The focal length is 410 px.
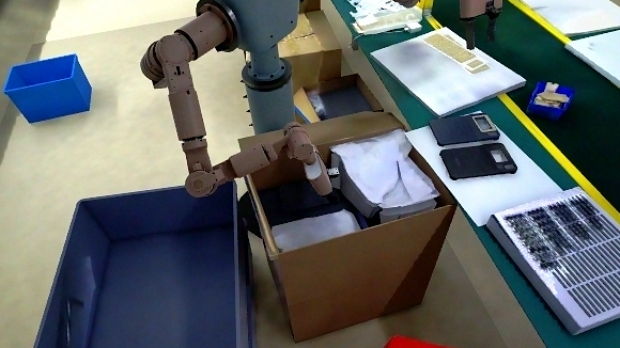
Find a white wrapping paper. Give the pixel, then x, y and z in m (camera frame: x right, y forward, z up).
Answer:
(356,171), at (0.155, 1.396, 0.009)

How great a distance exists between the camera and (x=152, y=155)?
7.912ft

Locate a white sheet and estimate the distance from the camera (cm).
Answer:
[510,194], 120.9 cm

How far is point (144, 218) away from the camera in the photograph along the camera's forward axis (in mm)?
1635

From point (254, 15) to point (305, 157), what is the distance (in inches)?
17.58

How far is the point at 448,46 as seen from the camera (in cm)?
168.9

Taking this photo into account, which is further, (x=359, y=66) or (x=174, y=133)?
(x=359, y=66)

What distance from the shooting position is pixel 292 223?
133.9cm

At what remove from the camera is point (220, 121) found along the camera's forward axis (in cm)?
258.9

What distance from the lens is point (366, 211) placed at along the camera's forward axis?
1375 mm

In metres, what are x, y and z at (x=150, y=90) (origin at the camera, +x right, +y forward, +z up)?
(-1.123, 2.845, 0.589)

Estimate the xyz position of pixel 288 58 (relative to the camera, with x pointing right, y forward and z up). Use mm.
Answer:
(-118, 2179, 615)

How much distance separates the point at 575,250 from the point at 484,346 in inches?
30.33

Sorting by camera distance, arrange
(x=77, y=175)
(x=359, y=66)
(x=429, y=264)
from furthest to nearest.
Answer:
1. (x=359, y=66)
2. (x=77, y=175)
3. (x=429, y=264)

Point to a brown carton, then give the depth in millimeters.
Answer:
(330, 320), 1591 millimeters

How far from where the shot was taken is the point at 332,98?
2325 millimetres

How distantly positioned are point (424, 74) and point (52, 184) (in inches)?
81.74

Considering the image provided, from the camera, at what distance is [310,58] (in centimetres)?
221.1

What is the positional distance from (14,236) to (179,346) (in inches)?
50.44

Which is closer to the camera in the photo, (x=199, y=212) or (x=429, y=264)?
(x=429, y=264)
